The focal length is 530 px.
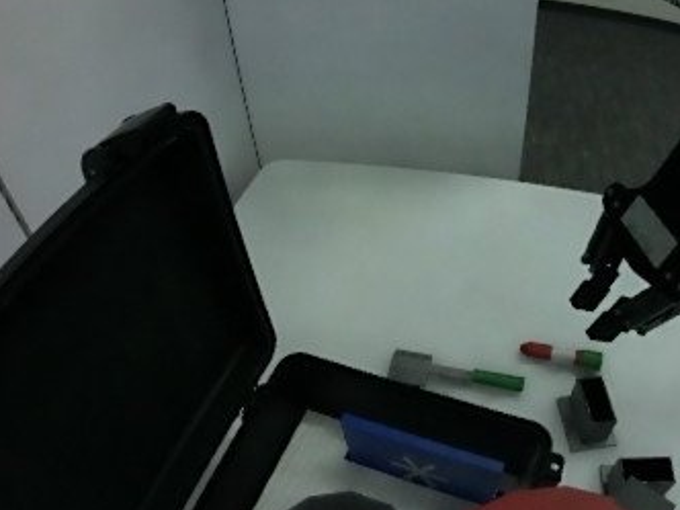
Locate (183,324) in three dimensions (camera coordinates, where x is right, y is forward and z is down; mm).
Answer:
(-107, 350, 44)

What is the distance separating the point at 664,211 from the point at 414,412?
235 mm

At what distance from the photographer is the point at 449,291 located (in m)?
0.58

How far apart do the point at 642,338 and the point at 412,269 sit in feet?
0.89

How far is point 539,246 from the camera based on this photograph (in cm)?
61.7

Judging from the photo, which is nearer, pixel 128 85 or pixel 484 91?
pixel 128 85

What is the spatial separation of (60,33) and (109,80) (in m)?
0.08

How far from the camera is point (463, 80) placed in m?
0.67

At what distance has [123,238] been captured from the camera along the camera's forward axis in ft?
0.94

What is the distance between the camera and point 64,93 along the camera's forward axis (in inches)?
17.28

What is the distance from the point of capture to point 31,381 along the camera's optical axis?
0.782 feet

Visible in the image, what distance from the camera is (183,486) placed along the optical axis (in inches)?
13.19

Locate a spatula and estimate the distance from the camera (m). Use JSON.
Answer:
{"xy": [414, 371], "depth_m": 0.492}

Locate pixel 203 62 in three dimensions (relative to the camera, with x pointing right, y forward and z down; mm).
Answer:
(-181, 657, -253)

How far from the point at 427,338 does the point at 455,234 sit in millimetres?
169

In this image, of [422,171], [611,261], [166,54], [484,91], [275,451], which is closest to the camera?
[611,261]

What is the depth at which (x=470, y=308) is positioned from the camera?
1.832 feet

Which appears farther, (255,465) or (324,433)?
(324,433)

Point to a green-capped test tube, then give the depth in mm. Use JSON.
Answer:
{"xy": [539, 351], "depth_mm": 487}

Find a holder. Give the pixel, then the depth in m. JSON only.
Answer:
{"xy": [592, 404], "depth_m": 0.440}

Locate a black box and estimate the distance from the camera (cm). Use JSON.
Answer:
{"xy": [58, 379], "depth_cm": 25.5}
